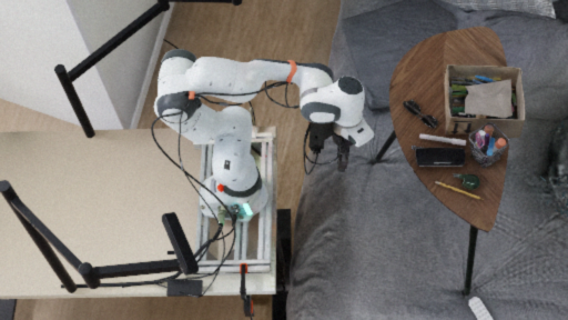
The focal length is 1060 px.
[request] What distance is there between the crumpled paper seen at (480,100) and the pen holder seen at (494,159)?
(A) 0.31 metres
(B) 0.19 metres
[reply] B
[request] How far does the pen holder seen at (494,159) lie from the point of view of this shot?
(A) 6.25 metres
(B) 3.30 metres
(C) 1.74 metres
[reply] B
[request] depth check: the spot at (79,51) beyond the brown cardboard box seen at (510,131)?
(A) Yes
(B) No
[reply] A
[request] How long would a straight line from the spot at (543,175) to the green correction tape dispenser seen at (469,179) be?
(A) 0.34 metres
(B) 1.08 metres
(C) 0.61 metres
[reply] C
